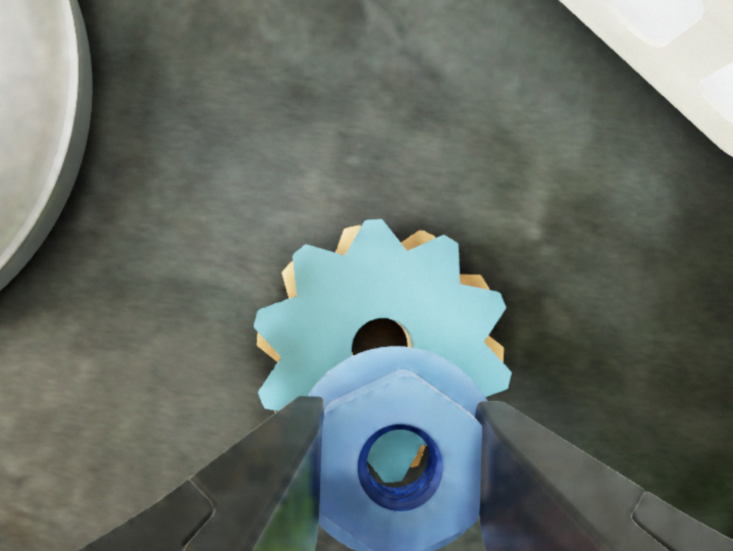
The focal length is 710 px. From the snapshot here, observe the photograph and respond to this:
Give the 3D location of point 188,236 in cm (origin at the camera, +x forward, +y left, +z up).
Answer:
(16.3, 4.1, 0.9)

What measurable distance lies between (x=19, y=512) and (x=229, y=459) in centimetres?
10.3

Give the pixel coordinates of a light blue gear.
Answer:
(393, 277)

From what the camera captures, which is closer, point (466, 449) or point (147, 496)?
point (466, 449)

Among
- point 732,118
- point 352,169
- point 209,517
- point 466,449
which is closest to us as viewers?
point 209,517

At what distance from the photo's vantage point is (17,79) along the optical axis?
0.434ft

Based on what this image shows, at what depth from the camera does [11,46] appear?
13.0cm

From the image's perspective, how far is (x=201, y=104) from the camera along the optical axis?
16.4 centimetres

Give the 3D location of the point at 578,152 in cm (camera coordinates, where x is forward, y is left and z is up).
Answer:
(16.7, -5.0, 2.9)

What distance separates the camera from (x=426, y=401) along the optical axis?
104 millimetres

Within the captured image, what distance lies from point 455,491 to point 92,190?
0.108 meters

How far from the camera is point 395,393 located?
0.104 m

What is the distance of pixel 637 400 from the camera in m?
0.164

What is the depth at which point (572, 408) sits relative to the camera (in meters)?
0.163

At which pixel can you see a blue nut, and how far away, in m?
(364, 389), 0.109 m

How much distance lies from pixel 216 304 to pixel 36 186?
45 mm

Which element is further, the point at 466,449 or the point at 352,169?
the point at 352,169

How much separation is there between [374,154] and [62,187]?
2.72 inches

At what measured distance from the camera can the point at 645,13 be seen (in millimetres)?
163
